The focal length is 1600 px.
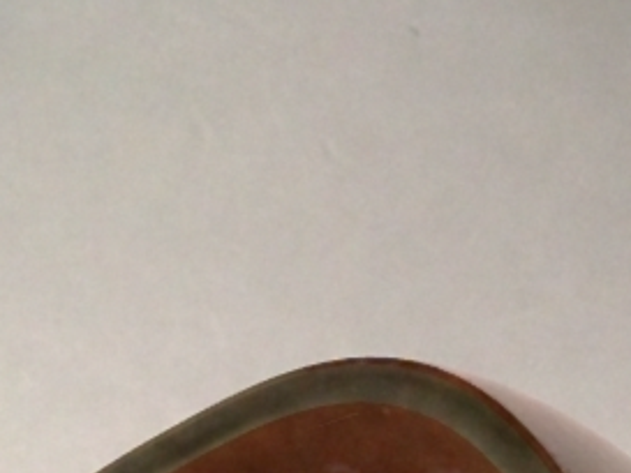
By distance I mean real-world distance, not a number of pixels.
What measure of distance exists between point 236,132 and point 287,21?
2.24 inches

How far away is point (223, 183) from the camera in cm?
76.7

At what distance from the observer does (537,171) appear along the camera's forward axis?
79.5 centimetres

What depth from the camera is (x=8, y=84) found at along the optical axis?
74.1cm

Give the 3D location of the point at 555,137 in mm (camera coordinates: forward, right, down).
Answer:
(793, 119, -49)

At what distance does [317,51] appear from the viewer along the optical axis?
2.507ft

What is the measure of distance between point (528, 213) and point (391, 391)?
68.3 centimetres

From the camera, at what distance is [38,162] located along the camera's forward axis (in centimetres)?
74.9

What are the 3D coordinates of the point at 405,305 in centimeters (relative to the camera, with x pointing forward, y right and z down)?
(79.3, 4.5, 3.4)

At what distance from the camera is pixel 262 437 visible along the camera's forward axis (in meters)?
0.12

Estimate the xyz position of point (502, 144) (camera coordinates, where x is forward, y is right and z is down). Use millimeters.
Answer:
(789, 92, -45)

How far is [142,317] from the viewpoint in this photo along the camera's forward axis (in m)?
0.77

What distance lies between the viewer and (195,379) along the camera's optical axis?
780 millimetres

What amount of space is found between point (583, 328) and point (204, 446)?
70.5 centimetres

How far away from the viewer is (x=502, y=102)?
2.576 feet
